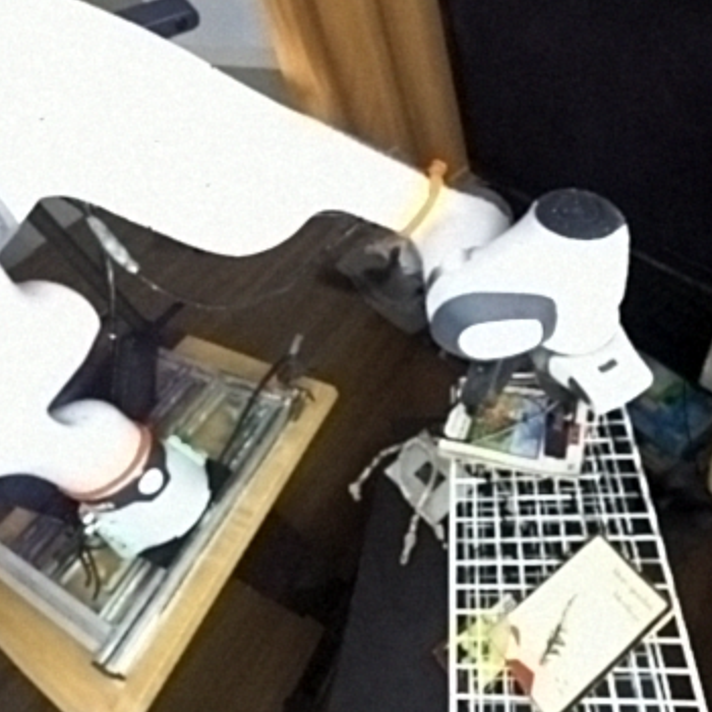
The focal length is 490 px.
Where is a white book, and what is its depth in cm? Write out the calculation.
Location: (611, 592)
Edge pixels: (517, 681), (636, 568)
Size in pixels = sqrt((636 - 517)^2 + (681 - 568)^2) = 164 px
True size ≈ 17.7 cm
Depth = focal length * true size / size in pixels = 490 * 17.7 / 164 = 52.9 cm
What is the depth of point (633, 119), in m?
0.99
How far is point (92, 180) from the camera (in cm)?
28.0
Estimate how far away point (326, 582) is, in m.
1.35
